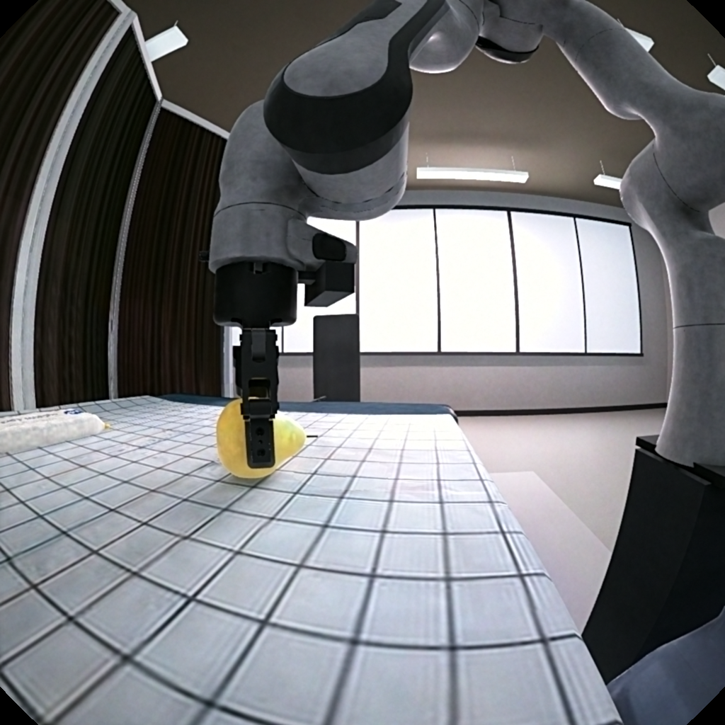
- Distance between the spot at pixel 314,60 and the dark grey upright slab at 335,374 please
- 1.355 m
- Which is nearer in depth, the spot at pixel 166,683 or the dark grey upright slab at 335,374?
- the spot at pixel 166,683
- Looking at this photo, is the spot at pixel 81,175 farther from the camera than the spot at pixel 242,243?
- yes
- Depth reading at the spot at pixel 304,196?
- 0.259 m
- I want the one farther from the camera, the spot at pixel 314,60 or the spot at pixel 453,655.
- the spot at pixel 314,60
